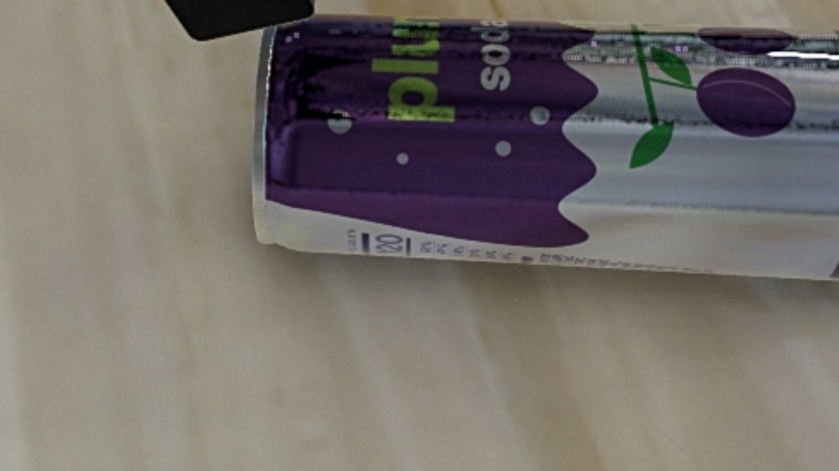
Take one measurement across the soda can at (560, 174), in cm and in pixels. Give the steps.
Actual size ≈ 5.1 cm
Edge pixels: (558, 264), (566, 20)
Size in pixels = sqrt((566 - 558)^2 + (264 - 20)^2) = 244 px
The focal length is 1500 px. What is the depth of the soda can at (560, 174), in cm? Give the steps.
Distance = focal length * actual size / size in pixels = 1500 * 5.1 / 244 = 31.4 cm
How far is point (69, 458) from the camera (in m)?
0.318
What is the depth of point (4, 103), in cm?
38.3
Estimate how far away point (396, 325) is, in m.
0.332
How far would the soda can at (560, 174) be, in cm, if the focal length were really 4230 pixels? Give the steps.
Distance = focal length * actual size / size in pixels = 4230 * 5.1 / 244 = 88.4 cm
